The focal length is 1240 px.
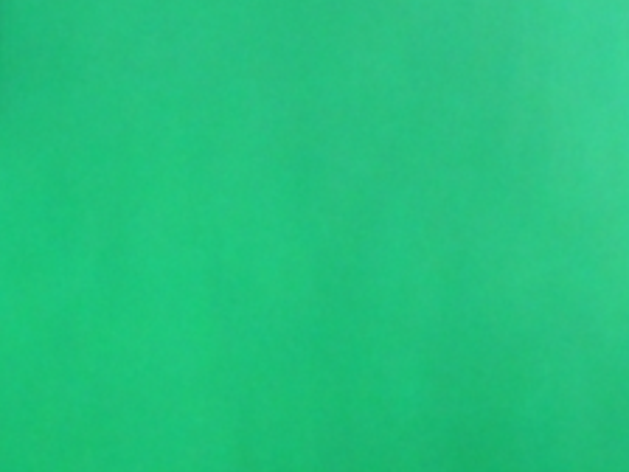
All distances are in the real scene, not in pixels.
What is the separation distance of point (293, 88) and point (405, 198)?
3.1 cm

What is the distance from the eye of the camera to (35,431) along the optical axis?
0.805ft

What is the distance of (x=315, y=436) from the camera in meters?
0.249

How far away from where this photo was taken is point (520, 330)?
25.1cm

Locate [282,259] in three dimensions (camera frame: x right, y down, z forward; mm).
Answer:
(-7, 5, 248)

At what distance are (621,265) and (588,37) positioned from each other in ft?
0.151

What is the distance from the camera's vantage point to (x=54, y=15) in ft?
0.806

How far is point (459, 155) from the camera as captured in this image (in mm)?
251

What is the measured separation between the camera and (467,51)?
0.822 feet

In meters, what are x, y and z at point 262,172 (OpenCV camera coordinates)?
(-0.010, -0.013, 0.248)

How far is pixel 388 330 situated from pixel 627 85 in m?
0.069

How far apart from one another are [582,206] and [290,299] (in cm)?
6.1

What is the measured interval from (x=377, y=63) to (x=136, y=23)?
0.050 meters

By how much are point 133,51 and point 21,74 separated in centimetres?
2.3

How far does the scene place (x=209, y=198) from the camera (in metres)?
0.248

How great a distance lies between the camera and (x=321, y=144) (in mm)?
249

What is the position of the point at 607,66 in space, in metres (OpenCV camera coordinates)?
(0.059, -0.034, 0.252)

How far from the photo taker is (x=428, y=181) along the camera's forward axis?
0.821ft
